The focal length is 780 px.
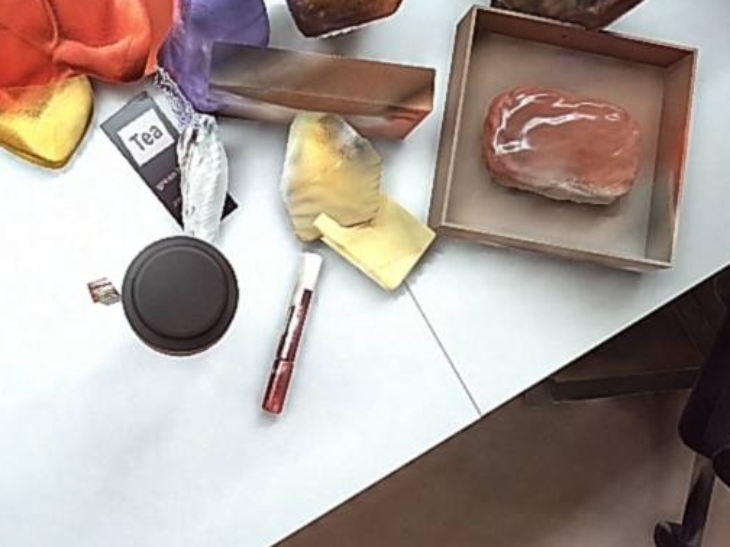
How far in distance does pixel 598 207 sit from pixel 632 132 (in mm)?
70

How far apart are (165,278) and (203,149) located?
0.205 m

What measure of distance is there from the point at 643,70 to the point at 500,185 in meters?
0.178

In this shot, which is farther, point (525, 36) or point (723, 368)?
point (723, 368)

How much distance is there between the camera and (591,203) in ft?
2.330

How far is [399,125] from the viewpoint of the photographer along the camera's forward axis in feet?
2.161

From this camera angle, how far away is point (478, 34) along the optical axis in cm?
72.3

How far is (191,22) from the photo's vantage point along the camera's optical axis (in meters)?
0.603

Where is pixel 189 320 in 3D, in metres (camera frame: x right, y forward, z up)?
(-0.099, 0.428, -0.026)

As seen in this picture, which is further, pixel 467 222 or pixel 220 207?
pixel 467 222

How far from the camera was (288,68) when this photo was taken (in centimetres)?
59.9

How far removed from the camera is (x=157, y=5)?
627 mm

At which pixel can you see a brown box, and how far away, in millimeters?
(232, 65), 590 millimeters

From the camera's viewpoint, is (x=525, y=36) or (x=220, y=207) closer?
(x=220, y=207)

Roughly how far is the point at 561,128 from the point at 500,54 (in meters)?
0.095

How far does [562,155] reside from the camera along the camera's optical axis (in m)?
0.684

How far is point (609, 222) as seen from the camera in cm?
73.1

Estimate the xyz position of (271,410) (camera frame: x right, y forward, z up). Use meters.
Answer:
(-0.078, 0.631, -0.110)
